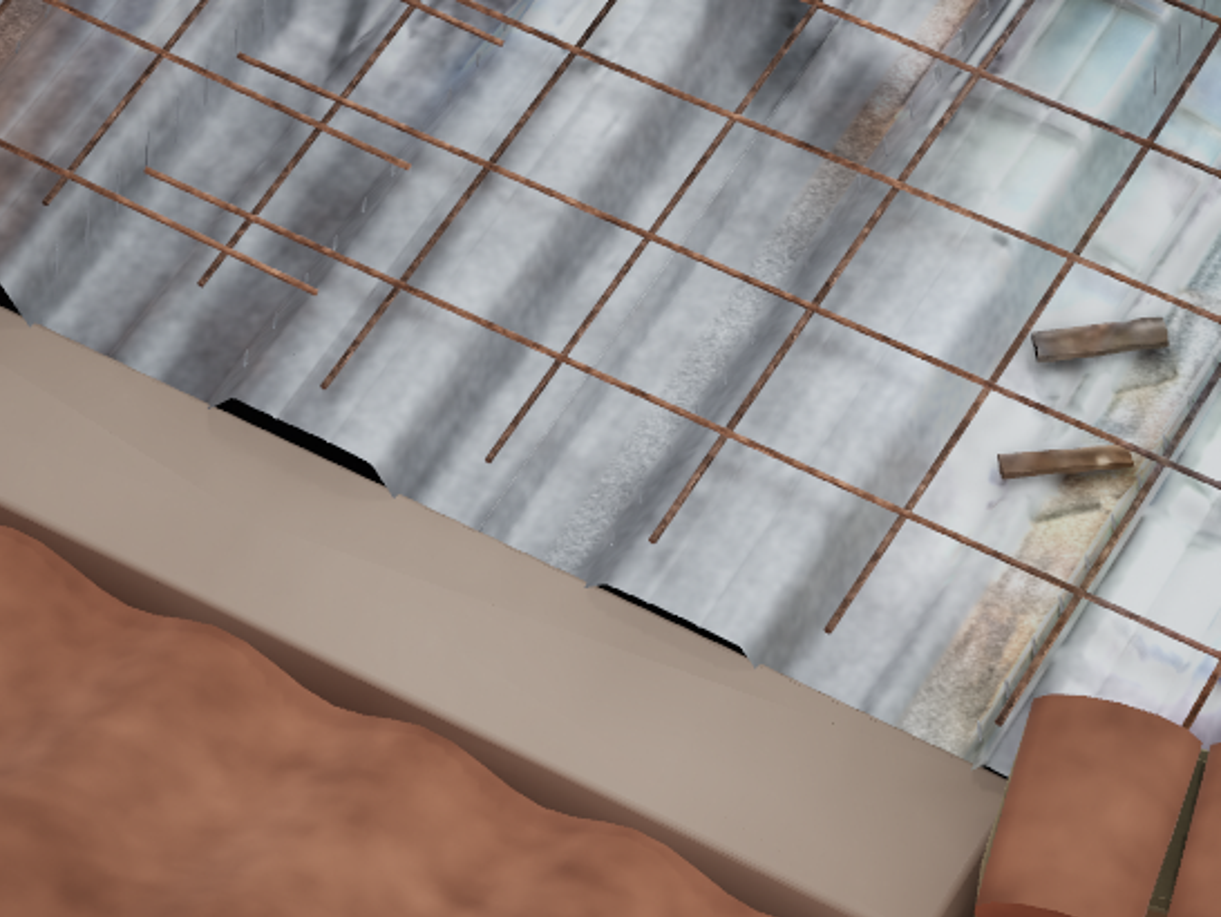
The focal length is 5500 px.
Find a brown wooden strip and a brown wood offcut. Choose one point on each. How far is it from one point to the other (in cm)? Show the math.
Brown wooden strip: at (1078, 455), depth ~ 439.7 cm
Brown wood offcut: at (1134, 341), depth ~ 446.6 cm
Offset across the image ~ 10.7 cm
Depth offset = 446.6 - 439.7 = 6.9 cm
Total distance = sqrt(offset across the image**2 + depth offset**2) = sqrt(10.7**2 + 6.9**2) = 12.7 cm
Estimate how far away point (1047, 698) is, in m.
4.065
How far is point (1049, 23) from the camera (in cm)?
461.4
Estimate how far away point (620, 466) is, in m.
4.392
